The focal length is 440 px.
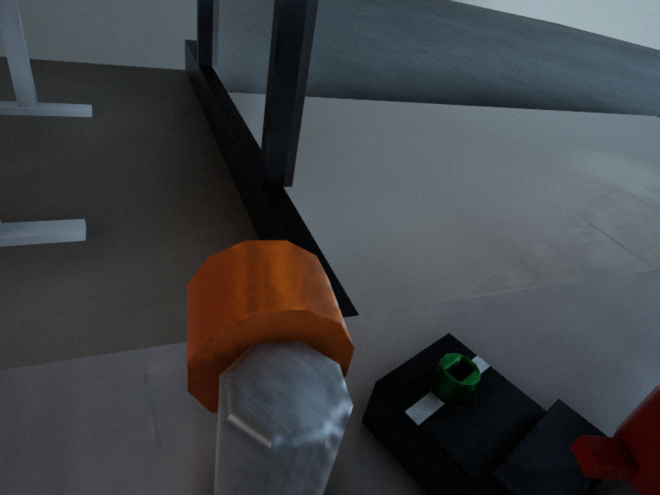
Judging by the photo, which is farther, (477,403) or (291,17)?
(291,17)

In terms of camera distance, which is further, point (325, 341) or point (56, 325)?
point (56, 325)

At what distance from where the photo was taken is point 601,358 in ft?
0.722

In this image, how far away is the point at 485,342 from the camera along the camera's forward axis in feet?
0.705

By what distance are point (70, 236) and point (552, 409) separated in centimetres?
146.2

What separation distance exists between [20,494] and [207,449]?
5.3cm

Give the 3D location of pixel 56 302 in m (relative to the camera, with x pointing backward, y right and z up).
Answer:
(-1.142, -0.706, -0.141)

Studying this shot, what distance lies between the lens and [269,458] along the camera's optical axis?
0.092m

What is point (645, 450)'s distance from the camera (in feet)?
0.338

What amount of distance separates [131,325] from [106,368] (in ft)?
3.463

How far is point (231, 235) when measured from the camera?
1513 millimetres

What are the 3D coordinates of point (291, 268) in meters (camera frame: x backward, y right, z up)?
(-0.122, -0.011, -0.006)

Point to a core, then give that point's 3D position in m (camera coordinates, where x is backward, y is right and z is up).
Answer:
(449, 383), at (-0.148, 0.040, -0.045)

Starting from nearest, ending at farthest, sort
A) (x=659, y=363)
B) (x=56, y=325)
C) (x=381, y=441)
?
(x=381, y=441)
(x=659, y=363)
(x=56, y=325)

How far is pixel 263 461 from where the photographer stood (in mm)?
94

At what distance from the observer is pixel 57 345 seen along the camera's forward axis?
1036mm

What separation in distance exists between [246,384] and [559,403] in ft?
0.361

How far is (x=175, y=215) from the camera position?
155.0 cm
